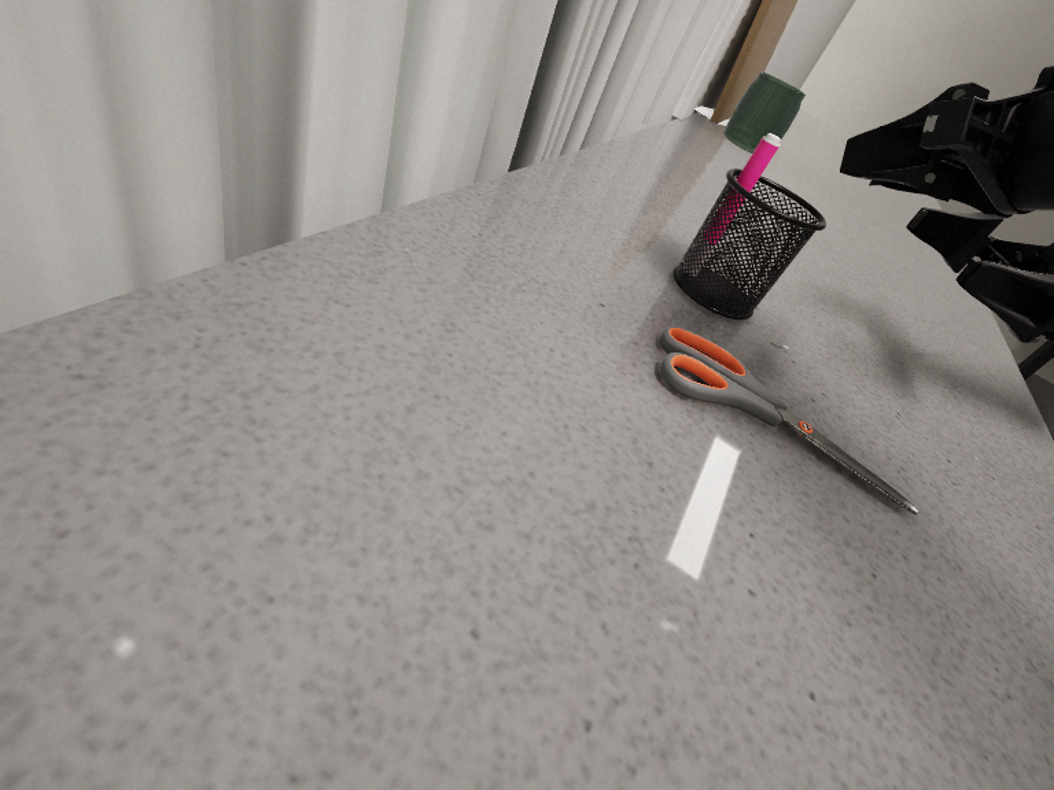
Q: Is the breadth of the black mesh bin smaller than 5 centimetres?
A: no
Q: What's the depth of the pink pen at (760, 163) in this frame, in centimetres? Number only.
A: 47.5
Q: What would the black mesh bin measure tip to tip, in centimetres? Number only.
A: 13.1
